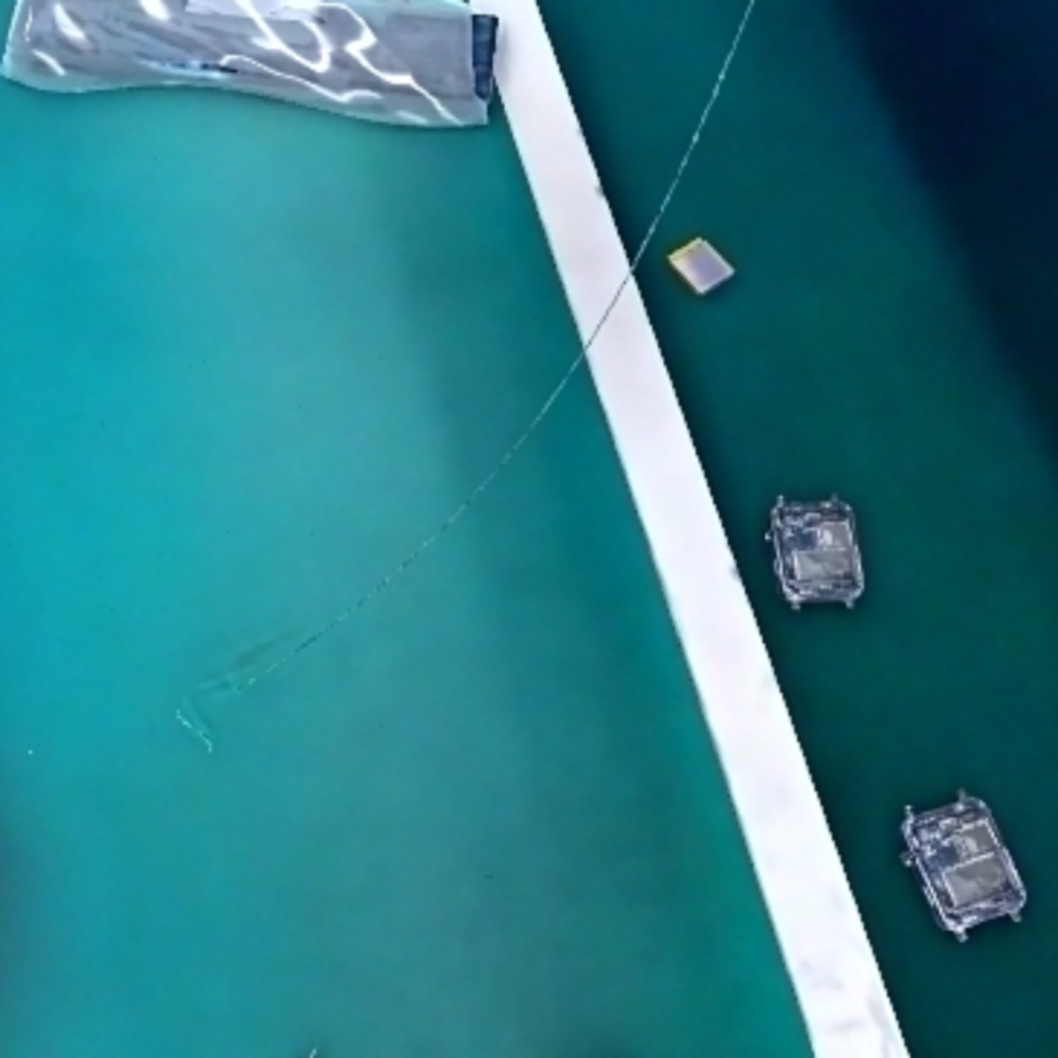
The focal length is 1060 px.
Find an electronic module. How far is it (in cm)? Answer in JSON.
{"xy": [943, 856], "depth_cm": 44.8}
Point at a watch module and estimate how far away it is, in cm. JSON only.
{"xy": [804, 534], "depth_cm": 49.7}
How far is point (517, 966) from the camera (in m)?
0.433
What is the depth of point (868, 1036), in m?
0.427
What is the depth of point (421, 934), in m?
0.436
